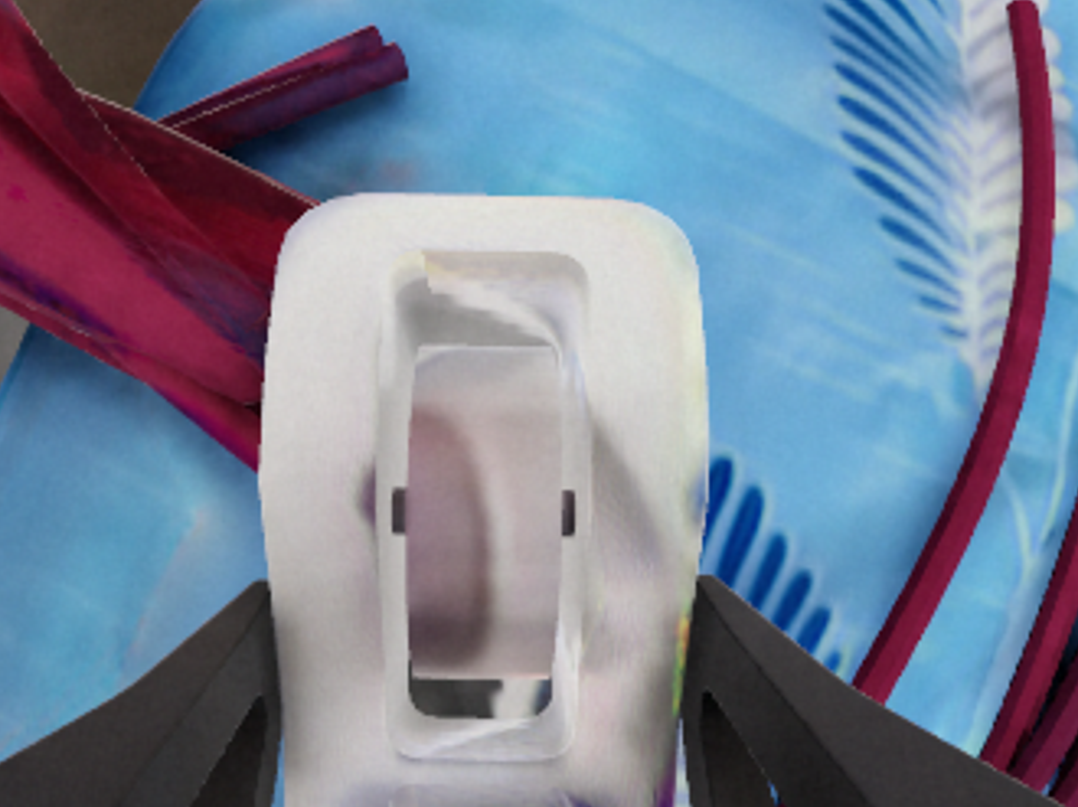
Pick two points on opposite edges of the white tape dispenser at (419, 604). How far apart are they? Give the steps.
True size: about 4.9 cm
Opposite edges: (271, 604), (692, 604)
Apparent size = 692 - 271 = 421 px
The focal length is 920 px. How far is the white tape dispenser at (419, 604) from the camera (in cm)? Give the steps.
Depth = focal length * true size / apparent size = 920 * 4.9 / 421 = 10.7 cm
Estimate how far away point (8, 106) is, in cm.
14.4
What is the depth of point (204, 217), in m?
0.138
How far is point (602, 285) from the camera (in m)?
0.104
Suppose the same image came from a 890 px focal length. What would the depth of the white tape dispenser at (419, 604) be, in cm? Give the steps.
Depth = focal length * true size / apparent size = 890 * 4.9 / 421 = 10.4 cm
